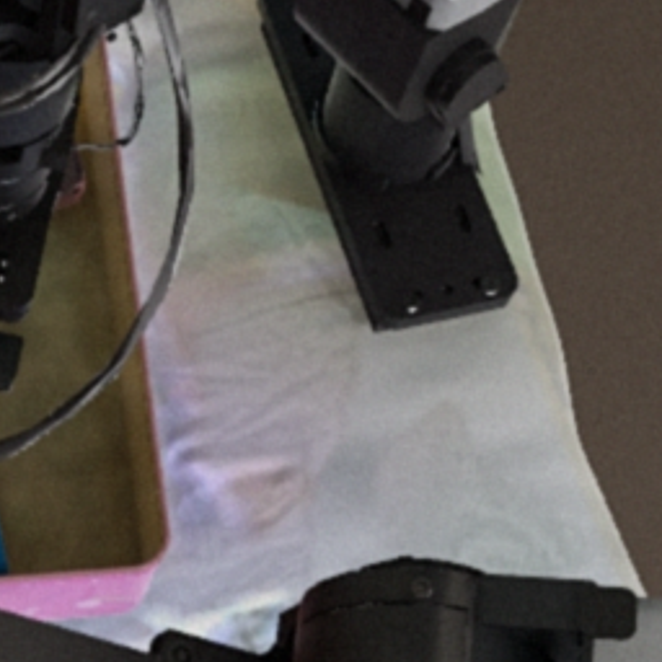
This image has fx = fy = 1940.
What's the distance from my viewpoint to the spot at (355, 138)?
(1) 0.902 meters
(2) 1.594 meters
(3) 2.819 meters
(1) 0.902 meters
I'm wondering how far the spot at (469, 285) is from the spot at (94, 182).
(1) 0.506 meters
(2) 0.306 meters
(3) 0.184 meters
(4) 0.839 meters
(3) 0.184 meters
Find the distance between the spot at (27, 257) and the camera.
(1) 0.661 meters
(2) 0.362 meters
(1) 0.661 meters
